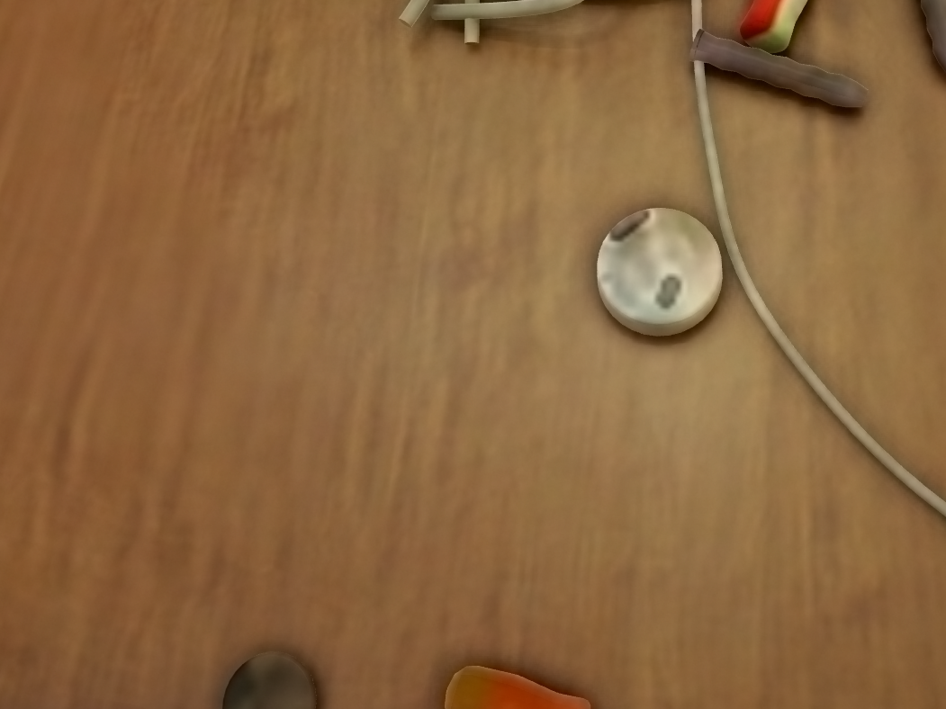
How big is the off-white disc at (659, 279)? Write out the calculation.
Real size ≈ 2.6 cm
Opposite edges: (655, 208), (663, 335)
Size in pixels = √((663 − 655)² + (335 − 208)²) = 127 px
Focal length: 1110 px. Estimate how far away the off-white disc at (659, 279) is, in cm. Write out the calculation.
Distance from the camera = focal length × real size ÷ size in pixels = 1110 × 2.6 ÷ 127 = 22.7 cm
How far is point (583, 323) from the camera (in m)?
0.232
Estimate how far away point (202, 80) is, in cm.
26.6
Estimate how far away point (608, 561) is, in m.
0.212
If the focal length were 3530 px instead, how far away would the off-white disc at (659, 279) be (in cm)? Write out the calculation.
Distance from the camera = focal length × real size ÷ size in pixels = 3530 × 2.6 ÷ 127 = 72.3 cm
